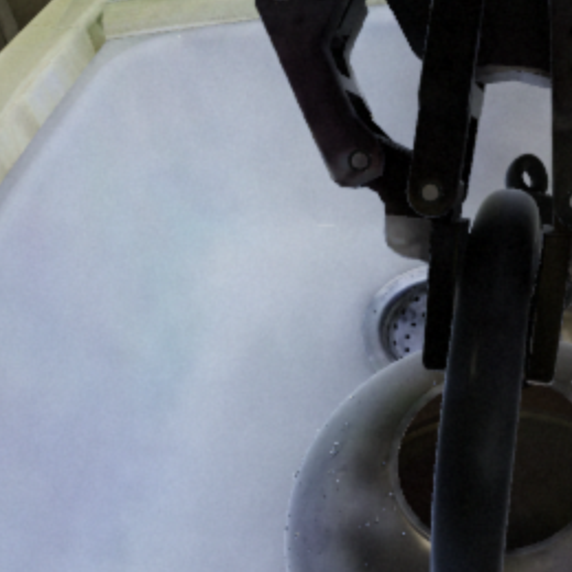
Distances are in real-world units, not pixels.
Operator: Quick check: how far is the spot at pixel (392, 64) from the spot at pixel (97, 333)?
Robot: 26.4 cm.
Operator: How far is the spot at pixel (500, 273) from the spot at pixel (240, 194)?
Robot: 41.3 cm.
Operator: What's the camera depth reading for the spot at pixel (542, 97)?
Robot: 44.7 cm.
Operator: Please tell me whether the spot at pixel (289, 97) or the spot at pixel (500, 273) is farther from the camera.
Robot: The spot at pixel (289, 97).
